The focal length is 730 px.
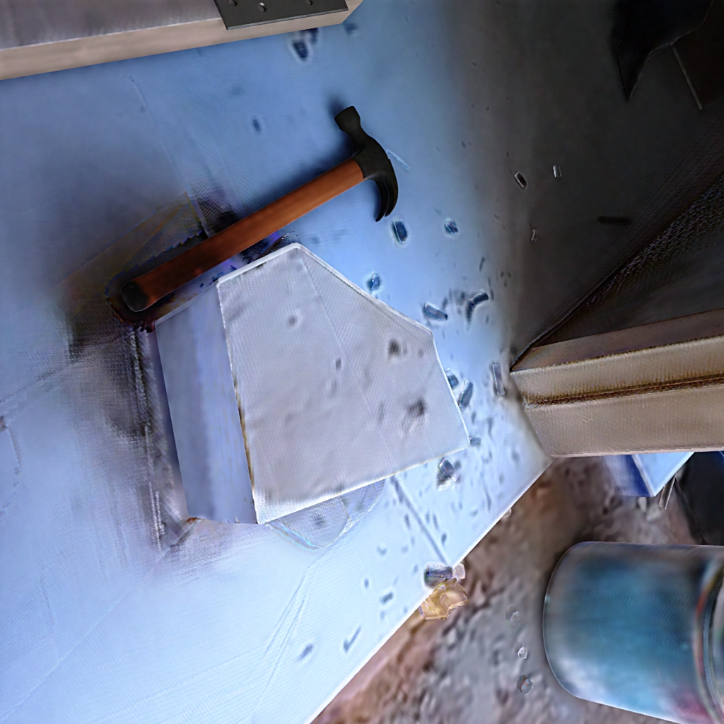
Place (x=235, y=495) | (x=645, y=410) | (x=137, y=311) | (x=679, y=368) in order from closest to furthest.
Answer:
(x=235, y=495) → (x=137, y=311) → (x=679, y=368) → (x=645, y=410)

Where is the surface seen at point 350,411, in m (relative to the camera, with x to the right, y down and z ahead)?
(-0.008, 0.032, 0.471)

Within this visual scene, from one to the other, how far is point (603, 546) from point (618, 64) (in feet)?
1.969

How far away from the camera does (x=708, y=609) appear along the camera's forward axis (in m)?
0.635

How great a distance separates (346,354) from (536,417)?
0.338 metres

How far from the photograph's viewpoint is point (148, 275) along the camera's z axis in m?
0.546

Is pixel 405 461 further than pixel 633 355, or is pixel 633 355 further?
pixel 633 355

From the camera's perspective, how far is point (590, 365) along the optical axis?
0.670m

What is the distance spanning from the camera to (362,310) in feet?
1.599

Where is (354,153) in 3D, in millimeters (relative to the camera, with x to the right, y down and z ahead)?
(-7, -192, 670)

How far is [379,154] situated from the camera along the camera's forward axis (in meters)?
0.669

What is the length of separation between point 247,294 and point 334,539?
0.241 metres

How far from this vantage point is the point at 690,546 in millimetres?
724

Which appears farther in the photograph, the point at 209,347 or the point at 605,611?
the point at 605,611

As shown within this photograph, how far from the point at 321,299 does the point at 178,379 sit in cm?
11.8

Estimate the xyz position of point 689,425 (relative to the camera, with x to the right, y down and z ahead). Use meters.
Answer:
(0.277, 0.054, 0.616)

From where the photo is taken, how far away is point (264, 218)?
601 millimetres

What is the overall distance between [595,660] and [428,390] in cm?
40.3

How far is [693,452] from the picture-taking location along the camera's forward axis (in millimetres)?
927

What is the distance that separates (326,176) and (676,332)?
327 millimetres

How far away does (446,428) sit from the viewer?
1.678 feet

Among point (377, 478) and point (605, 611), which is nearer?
point (377, 478)

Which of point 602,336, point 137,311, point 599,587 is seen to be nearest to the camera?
point 137,311
